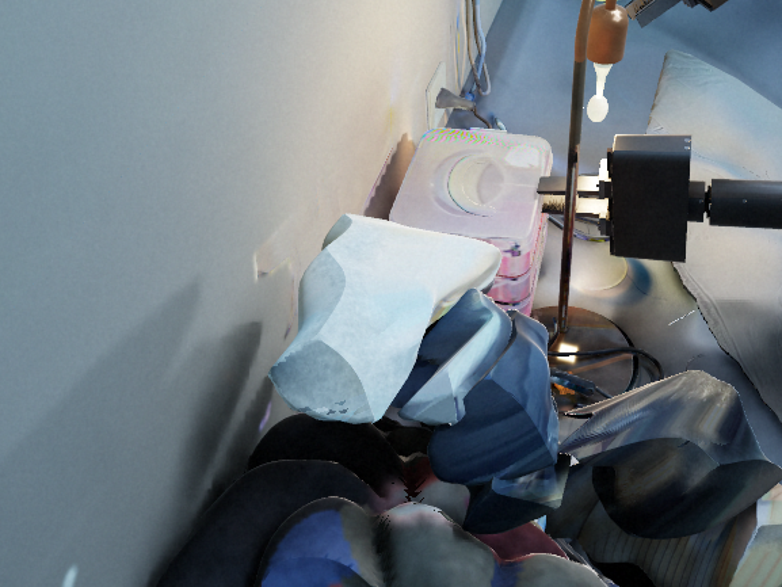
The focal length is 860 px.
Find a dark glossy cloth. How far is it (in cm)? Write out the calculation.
Location: (683, 476)
Edges: (597, 496), (742, 407)
Size in pixels = √((742 - 597)² + (496 - 407)²) = 170 px
True size ≈ 12.7 cm
Distance from the camera = focal length × true size / size in pixels = 860 × 12.7 / 170 = 64.2 cm
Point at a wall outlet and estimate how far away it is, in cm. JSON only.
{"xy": [435, 87], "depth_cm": 111.5}
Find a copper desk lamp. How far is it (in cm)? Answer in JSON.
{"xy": [602, 37], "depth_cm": 81.6}
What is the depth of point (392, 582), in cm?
57.0
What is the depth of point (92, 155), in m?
0.461
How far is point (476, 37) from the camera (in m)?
1.268
